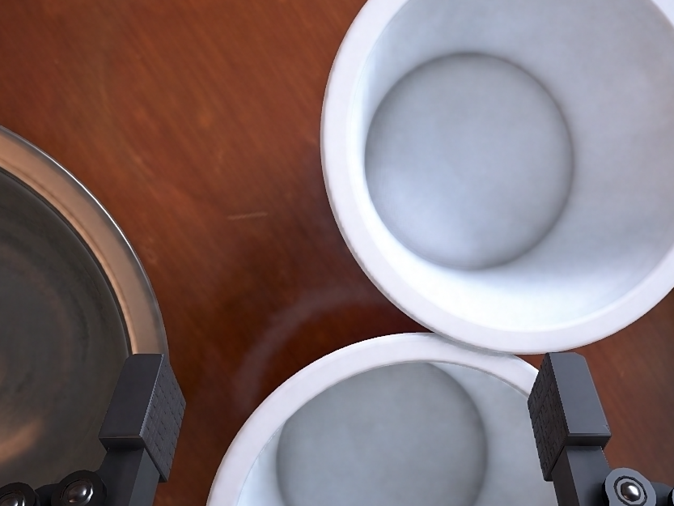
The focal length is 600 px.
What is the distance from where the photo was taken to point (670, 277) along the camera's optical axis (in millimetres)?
159

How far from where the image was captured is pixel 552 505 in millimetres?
180

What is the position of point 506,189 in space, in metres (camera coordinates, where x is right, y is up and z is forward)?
(0.060, 0.023, 0.208)

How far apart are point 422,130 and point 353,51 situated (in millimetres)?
63

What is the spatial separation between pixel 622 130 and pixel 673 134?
2.0 cm

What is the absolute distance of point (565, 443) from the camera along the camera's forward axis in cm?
10.0

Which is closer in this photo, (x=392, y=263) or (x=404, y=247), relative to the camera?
(x=392, y=263)

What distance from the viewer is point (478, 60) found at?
0.673 ft

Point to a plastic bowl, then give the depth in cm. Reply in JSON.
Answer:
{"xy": [510, 169], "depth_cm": 20.8}

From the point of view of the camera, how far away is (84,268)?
0.190 metres

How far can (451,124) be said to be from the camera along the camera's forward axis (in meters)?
0.205

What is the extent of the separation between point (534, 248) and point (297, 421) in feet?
0.339

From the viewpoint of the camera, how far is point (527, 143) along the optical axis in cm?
20.8

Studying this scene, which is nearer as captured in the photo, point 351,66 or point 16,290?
point 351,66

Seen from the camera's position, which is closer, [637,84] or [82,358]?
[637,84]

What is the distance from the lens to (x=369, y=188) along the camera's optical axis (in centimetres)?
20.4

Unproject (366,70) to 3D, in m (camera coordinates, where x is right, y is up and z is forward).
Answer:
(0.008, 0.048, 0.158)

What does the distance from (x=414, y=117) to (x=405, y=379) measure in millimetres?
92
